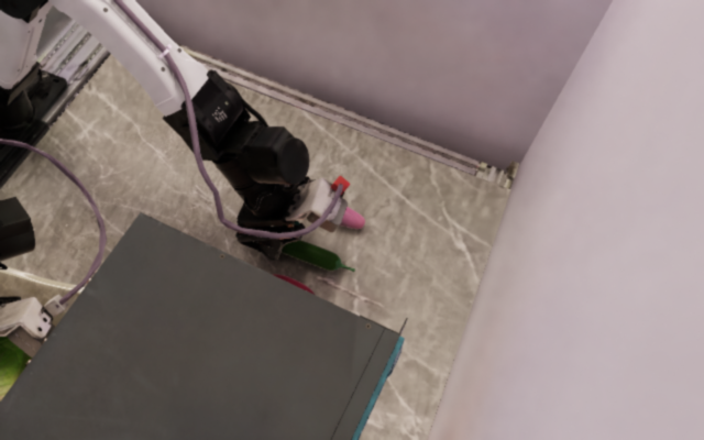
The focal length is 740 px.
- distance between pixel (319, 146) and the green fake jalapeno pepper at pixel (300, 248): 0.207 meters
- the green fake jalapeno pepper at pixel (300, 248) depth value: 1.058 meters
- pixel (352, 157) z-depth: 1.185 meters
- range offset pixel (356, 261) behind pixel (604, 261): 0.638 meters
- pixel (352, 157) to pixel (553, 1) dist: 0.394 meters
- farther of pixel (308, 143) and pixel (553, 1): Pixel (308, 143)
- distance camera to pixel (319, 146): 1.189 meters
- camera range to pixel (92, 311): 0.670 meters
